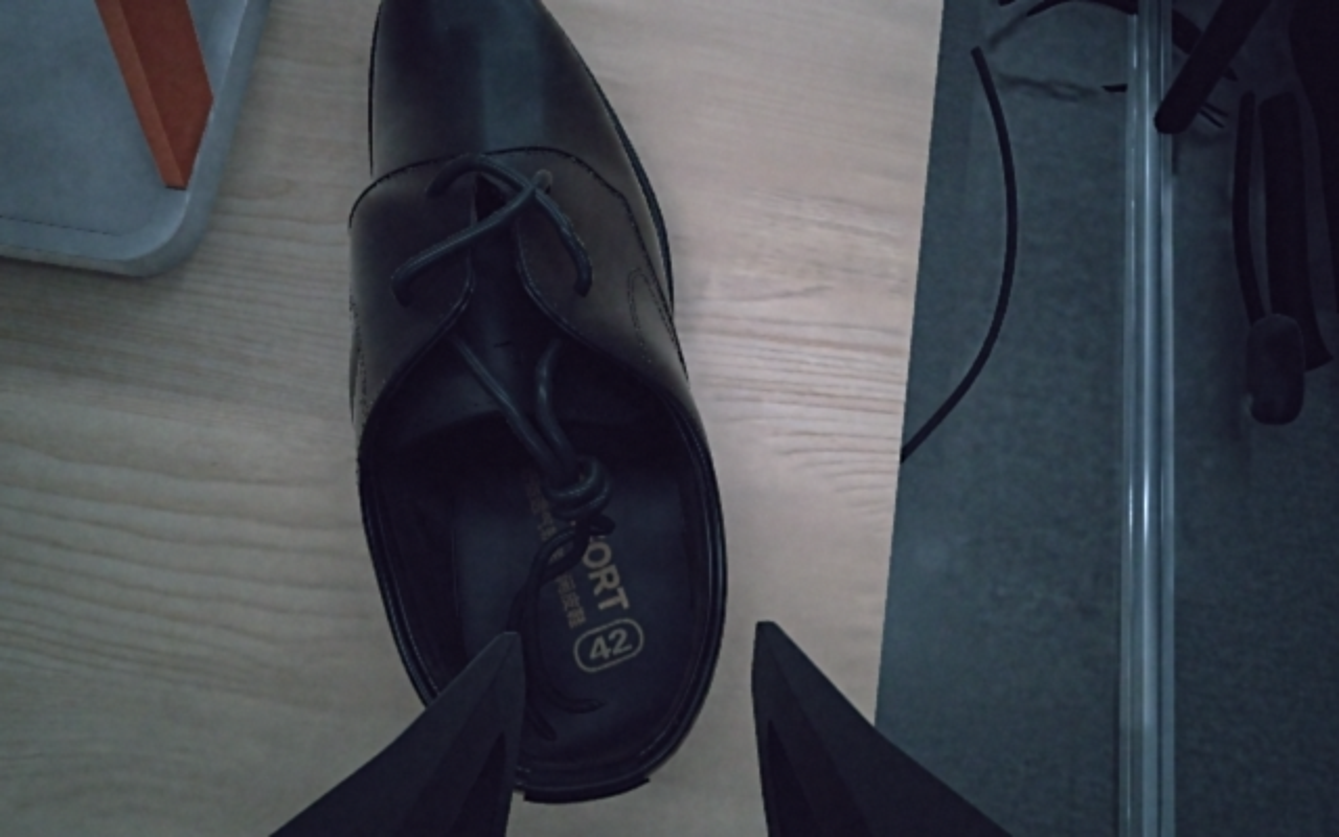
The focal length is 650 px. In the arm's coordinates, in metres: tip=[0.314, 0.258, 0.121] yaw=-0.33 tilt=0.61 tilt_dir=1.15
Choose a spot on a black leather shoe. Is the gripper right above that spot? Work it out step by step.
Black leather shoe: pixel (488, 511)
Where the gripper would land: (625, 601)
Error right in the picture ≈ -0.042 m
Error up in the picture ≈ 0.026 m
Picture right, in the arm's axes = (cos(yaw), sin(yaw)) = (cos(-0.33), sin(-0.33)) = (0.946, -0.324)
Picture up, in the arm's axes = (-sin(yaw), cos(yaw)) = (0.324, 0.946)
Move = error right × picture right + error up × picture up = -0.042 × (0.946, -0.324) + 0.026 × (0.324, 0.946) = (-0.031, 0.038) m
New position = tip + move = (0.314, 0.258) + (-0.031, 0.038) = (0.283, 0.296) m
Length of the move = √((-0.031)² + 0.038²) = 0.049 m
Lined up (within 0.02 m)? 0.049 ≥ 0.02, so no
